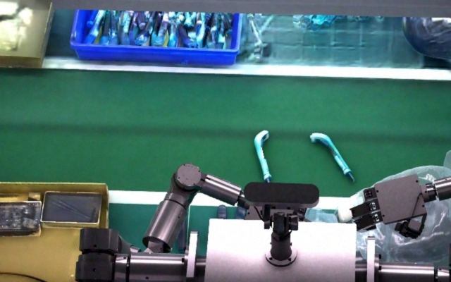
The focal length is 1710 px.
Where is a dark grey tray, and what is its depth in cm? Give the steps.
Position in the image: (84, 205)
Edge pixels: (42, 209), (102, 211)
Size in pixels = √((102 - 42)² + (211 - 209)²) = 60 px
True size ≈ 15.3 cm
Distance = focal length × true size / size in pixels = 1710 × 15.3 / 60 = 436.1 cm
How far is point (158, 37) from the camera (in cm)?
464.4
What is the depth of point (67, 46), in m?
4.704
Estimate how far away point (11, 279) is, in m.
4.215
